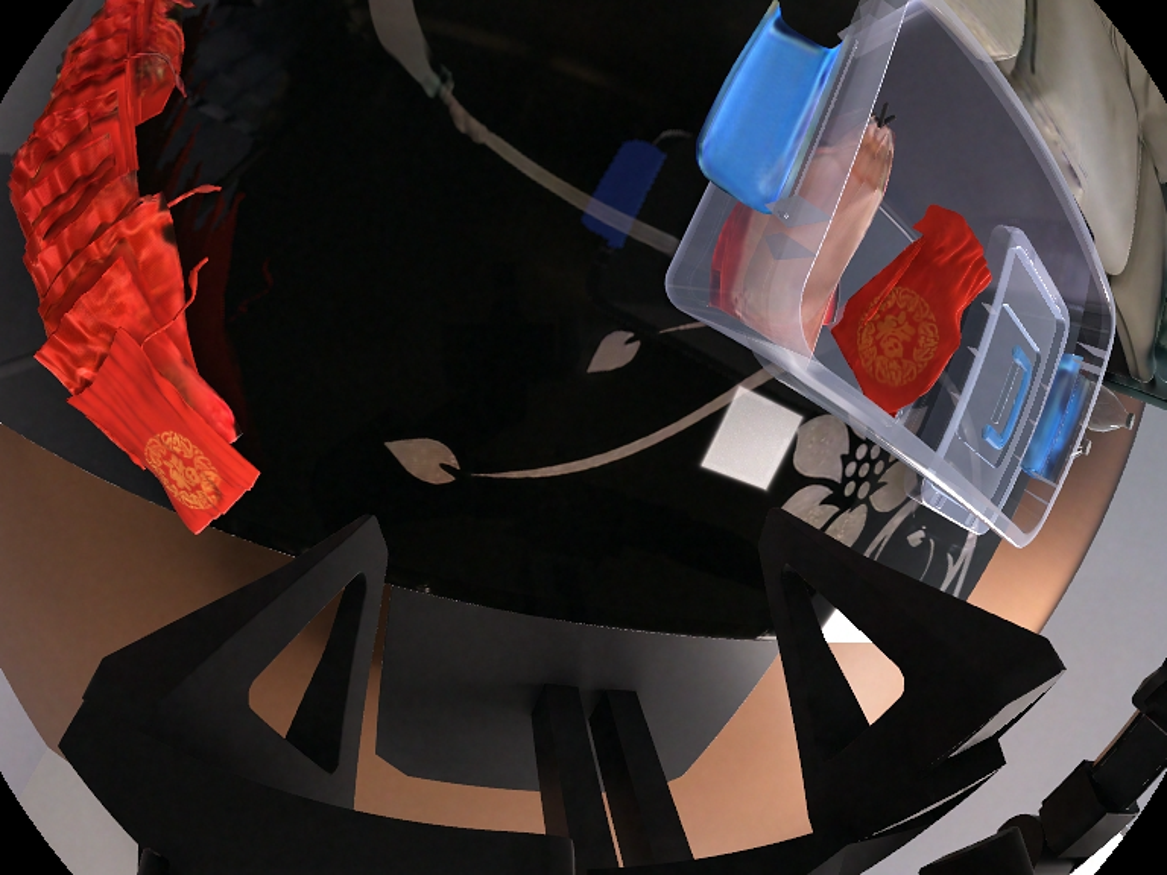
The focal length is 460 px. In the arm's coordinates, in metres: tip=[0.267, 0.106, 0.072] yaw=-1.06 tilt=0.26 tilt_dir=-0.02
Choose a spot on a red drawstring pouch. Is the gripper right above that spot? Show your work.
Red drawstring pouch: pixel (202, 470)
Spot straight below the gripper: (533, 386)
Error right in the picture ≈ -0.215 m
Error up in the picture ≈ -0.031 m
Picture right, in the arm's axes = (cos(yaw), sin(yaw)) = (cos(-1.06), sin(-1.06)) = (0.489, -0.872)
Picture up, in the arm's axes = (-sin(yaw), cos(yaw)) = (0.872, 0.489)
Move = error right × picture right + error up × picture up = -0.215 × (0.489, -0.872) + (-0.031) × (0.872, 0.489) = (-0.132, 0.172) m
Goal = tip + move = (0.267, 0.106) + (-0.132, 0.172) = (0.135, 0.278) m
Distance to move = √((-0.132)² + 0.172²) = 0.217 m
Lined up (within 0.02 m)? 0.217 ≥ 0.02, so no
